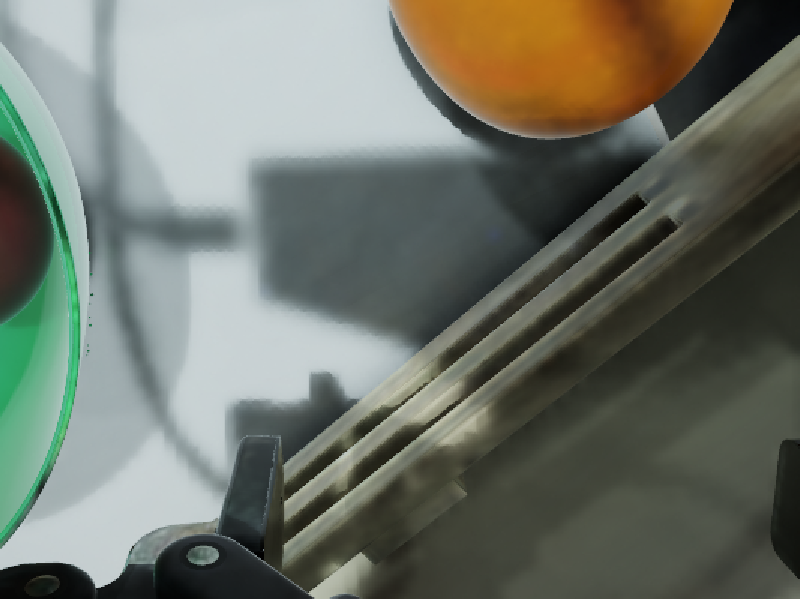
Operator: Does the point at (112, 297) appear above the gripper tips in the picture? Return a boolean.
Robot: True.
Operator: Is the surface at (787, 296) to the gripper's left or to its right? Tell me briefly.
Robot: right
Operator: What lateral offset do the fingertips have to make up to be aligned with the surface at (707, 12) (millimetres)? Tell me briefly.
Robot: Roughly 34 mm right.
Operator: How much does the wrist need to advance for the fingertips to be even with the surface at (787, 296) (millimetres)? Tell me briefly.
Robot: It's 77 mm.
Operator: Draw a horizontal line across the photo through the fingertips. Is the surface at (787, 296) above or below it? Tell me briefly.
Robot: In the photo, the surface at (787, 296) is above the fingertips.
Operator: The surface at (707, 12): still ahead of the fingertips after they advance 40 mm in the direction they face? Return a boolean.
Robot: False
